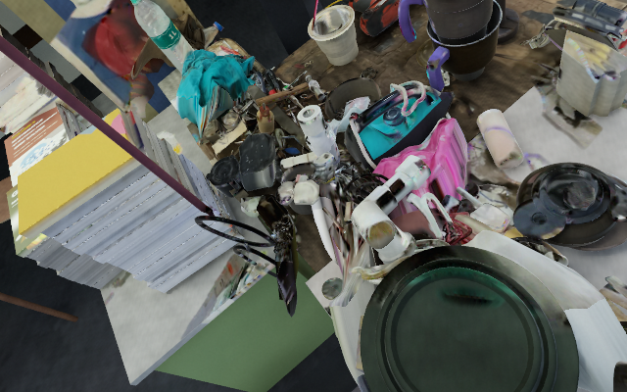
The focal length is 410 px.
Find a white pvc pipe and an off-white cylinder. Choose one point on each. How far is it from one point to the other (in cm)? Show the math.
White pvc pipe: pixel (419, 171), depth ~ 71.9 cm
Off-white cylinder: pixel (513, 155), depth ~ 76.8 cm
Offset in the image plane ~ 19.0 cm
Depth offset = 76.8 - 71.9 = 4.9 cm
Total distance = sqrt(offset in the image plane**2 + depth offset**2) = sqrt(19.0**2 + 4.9**2) = 19.6 cm
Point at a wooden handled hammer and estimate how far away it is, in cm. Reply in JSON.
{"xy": [265, 100], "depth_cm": 105.6}
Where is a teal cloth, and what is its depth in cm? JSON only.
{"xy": [197, 97], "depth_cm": 105.1}
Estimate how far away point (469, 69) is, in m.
0.863
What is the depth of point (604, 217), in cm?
62.3
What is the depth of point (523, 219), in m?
0.660
